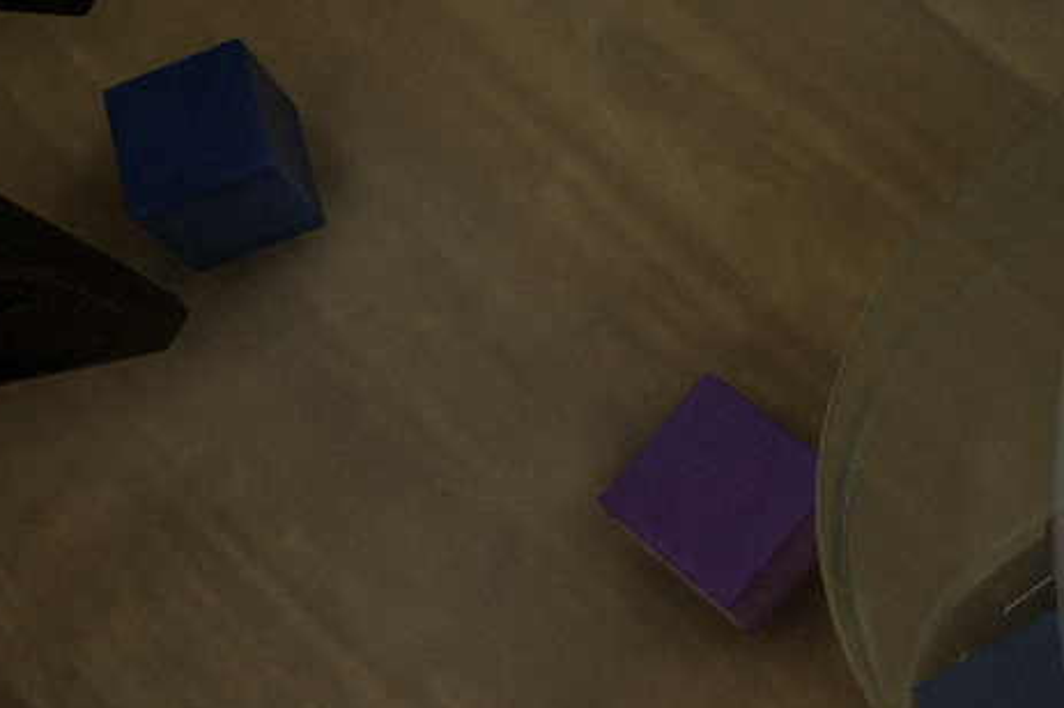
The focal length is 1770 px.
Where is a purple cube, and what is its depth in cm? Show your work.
Location: (734, 504)
Edge pixels: (672, 572), (788, 432)
Span in pixels = √((788 - 672)² + (572 - 432)²) = 182 px
Physical span ≈ 2.6 cm
Depth = focal length · physical span / span in pixels = 1770 · 2.6 / 182 = 25.3 cm
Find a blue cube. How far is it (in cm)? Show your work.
Location: (217, 168)
Edge pixels: (175, 62), (247, 254)
Span in pixels = √((247 - 175)² + (254 - 62)²) = 205 px
Physical span ≈ 3.5 cm
Depth = focal length · physical span / span in pixels = 1770 · 3.5 / 205 = 30.2 cm
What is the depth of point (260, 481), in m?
0.298
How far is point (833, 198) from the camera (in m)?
0.290
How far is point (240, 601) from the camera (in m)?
0.293
